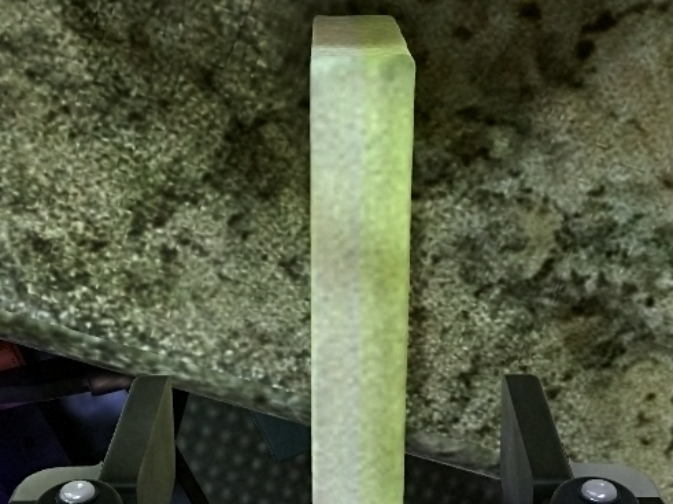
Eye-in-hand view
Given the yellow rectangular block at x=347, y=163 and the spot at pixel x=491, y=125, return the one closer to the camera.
the yellow rectangular block at x=347, y=163
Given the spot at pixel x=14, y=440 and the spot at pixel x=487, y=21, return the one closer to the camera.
the spot at pixel x=487, y=21
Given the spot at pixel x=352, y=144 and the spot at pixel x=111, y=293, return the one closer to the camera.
the spot at pixel x=352, y=144
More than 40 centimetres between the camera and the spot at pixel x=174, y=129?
no
